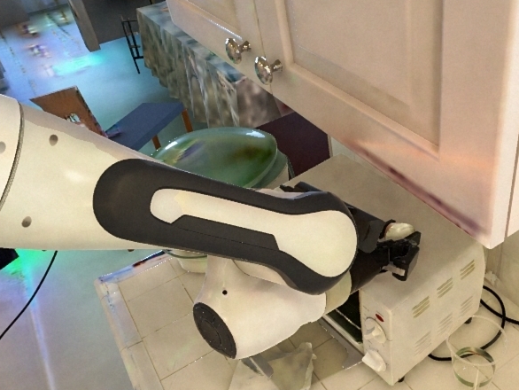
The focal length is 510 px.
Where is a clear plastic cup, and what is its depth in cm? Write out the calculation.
Pixel: (490, 340)
Endpoints: (471, 314), (487, 389)
Span in pixels = sqrt((487 - 471)^2 + (389 - 314)^2) = 77 px
Physical span: about 12.3 cm
Depth = focal length * physical span / span in pixels = 510 * 12.3 / 77 = 81.5 cm
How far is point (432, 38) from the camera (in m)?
0.371
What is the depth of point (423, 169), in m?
0.438
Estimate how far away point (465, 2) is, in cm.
32.2
